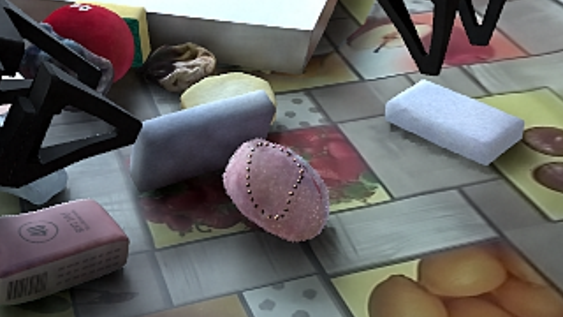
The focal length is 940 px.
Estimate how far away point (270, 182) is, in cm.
53.9
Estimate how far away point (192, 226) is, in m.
0.573
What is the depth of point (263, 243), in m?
0.560
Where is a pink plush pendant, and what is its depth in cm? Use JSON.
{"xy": [287, 212], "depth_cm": 53.7}
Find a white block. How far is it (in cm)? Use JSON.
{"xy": [157, 148], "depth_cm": 57.2}
